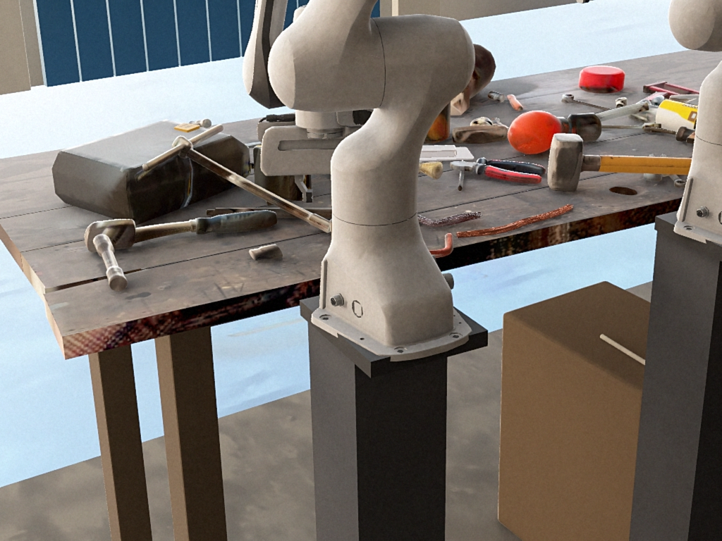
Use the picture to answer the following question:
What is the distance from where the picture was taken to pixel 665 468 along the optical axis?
1.972 metres

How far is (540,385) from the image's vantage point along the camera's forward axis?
2.441 meters

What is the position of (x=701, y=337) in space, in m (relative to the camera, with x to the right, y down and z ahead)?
(0.533, 0.105, 1.824)

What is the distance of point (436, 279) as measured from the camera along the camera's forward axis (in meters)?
1.467

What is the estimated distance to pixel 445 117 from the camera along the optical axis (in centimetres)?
226.4

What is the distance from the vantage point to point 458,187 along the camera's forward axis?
2018 mm

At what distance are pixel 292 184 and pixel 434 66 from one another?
0.626 meters

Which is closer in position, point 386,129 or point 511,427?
point 386,129

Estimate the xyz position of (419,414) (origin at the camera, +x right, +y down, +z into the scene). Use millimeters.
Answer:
(80, 195, 1577)

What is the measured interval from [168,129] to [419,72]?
2.566 feet

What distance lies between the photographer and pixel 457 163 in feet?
6.879

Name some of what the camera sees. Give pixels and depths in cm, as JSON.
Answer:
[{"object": "yellow handled grey hammer", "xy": [570, 156], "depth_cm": 197.2}, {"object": "silver metal rod", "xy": [180, 149], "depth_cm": 192.4}, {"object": "short red cylinder", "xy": [598, 84], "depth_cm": 257.1}]

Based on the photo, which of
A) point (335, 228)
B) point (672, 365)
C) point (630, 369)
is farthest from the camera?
point (630, 369)

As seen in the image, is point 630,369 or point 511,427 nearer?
point 630,369

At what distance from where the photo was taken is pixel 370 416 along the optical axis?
1538mm

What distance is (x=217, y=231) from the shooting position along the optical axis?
1844 millimetres

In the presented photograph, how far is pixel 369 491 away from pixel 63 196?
30.56 inches

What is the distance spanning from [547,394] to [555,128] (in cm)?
58.1
